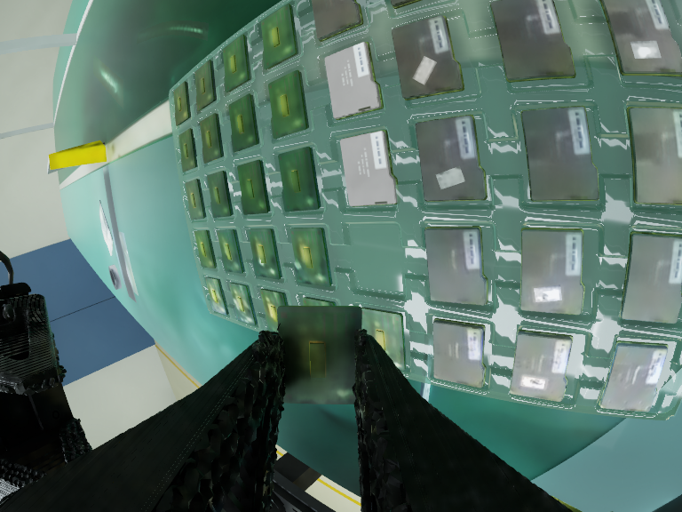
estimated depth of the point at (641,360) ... 3 inches
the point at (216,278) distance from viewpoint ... 10 inches
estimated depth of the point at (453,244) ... 5 inches
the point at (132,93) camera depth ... 12 inches
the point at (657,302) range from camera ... 3 inches
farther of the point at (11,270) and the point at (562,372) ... the point at (11,270)
